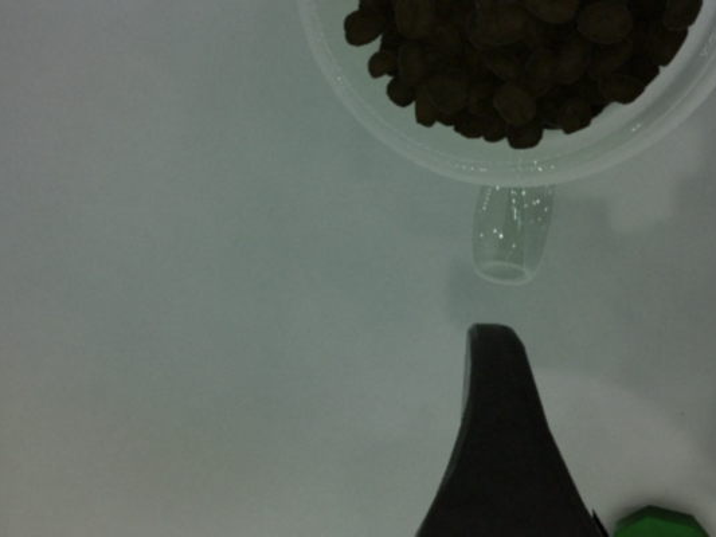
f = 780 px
What is the Euclidean distance between the spot at (24, 230) and the bean at (513, 97), in centimetres? Round it. Don't use digits.
twenty-four centimetres

Could you estimate how far the spot at (15, 396) is from the camera, in centimetres? Round it. Don't use digits.
thirty-six centimetres

What's the camera's distance to the bean at (513, 97), in centimetres? Round it. Don't use digits.
sixteen centimetres

Has the spot at (157, 200) got more than 50 centimetres of space between it and the camera? Return a boolean.
false

Could you estimate how far the spot at (443, 116) is from the camera, in centimetres? Round it. Don't use digits.
seventeen centimetres

For the log: distance between the spot at (157, 200) and the spot at (79, 94), in centimetres? Round it. Don't use digits.
five centimetres

what depth is the spot at (128, 106) at
I need it in centimetres. Round it. Don't use digits.
twenty-nine centimetres

